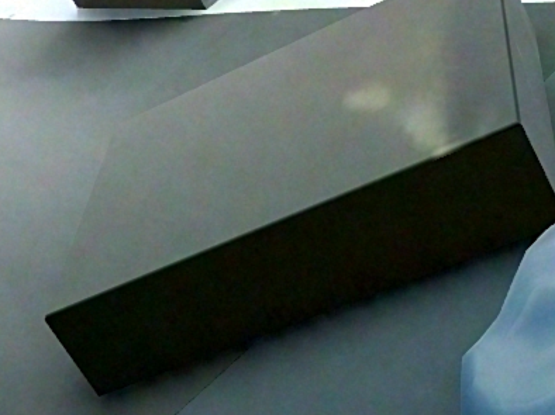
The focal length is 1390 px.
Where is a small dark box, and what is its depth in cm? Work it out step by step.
Pixel: (169, 252)
Edges: (49, 305), (543, 78)
Span in pixels = √((543 - 49)² + (305 - 78)²) = 544 px
True span ≈ 13.8 cm
Depth = focal length × true span / span in pixels = 1390 × 13.8 / 544 = 35.3 cm
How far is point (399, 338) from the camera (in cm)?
32.4
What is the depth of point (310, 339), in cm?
34.5
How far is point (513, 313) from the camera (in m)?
0.240
